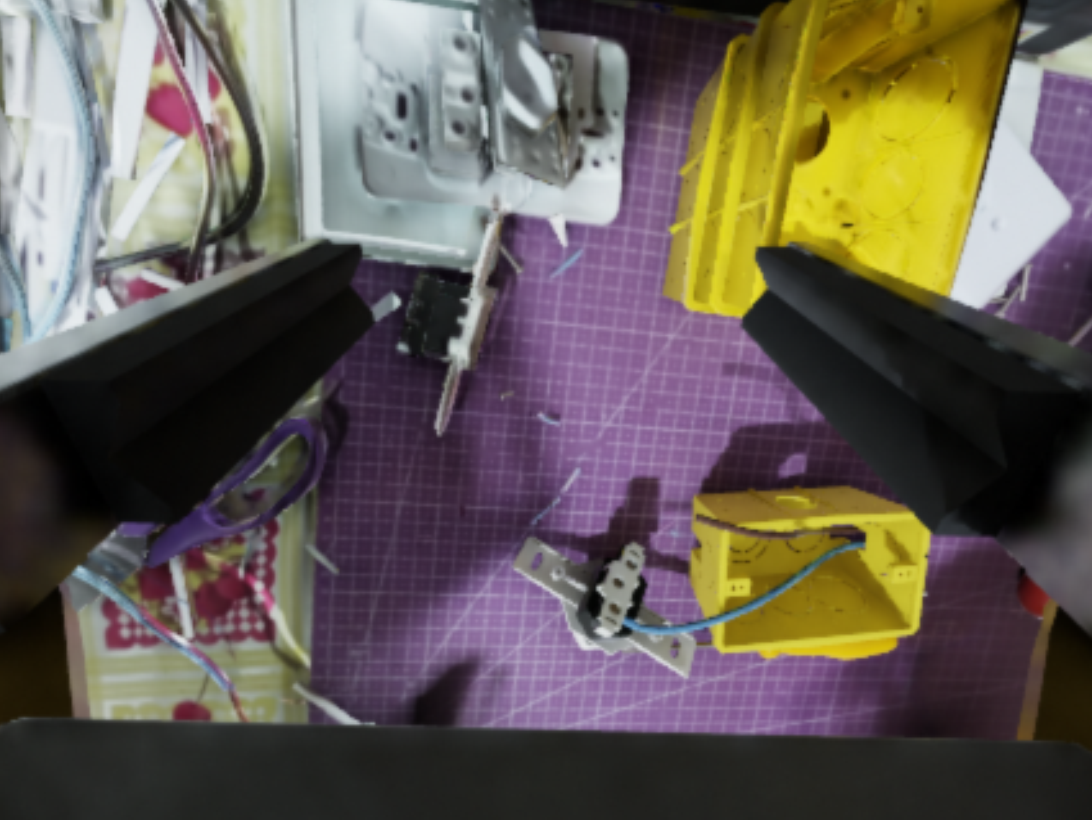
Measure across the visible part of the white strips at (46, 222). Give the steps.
Actual span ≈ 10.8 cm
Edge pixels: (36, 328), (62, 64)
Span in the image = √((62 - 36)² + (328 - 64)²) = 265 px
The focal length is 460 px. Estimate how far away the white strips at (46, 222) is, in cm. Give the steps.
Distance from the camera = focal length · actual span / span in the image = 460 · 10.8 / 265 = 18.7 cm
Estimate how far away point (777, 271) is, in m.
0.096
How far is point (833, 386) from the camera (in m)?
0.078
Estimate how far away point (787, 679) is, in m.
0.276
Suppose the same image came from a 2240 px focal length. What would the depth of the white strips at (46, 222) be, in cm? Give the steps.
Distance from the camera = focal length · actual span / span in the image = 2240 · 10.8 / 265 = 91.3 cm
